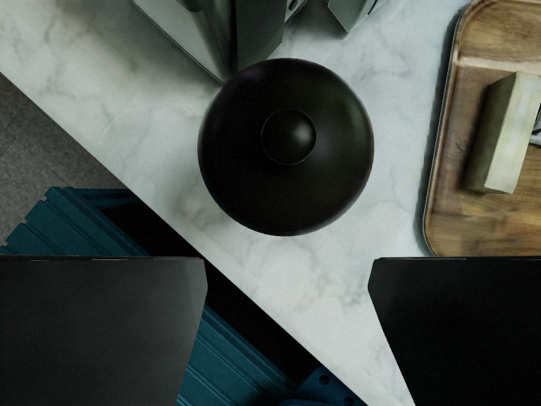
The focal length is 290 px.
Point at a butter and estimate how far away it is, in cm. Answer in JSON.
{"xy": [511, 116], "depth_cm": 28.7}
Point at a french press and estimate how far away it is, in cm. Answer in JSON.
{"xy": [272, 147], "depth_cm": 12.2}
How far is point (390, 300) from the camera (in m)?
0.07
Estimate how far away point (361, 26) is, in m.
0.33
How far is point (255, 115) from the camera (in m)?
0.14
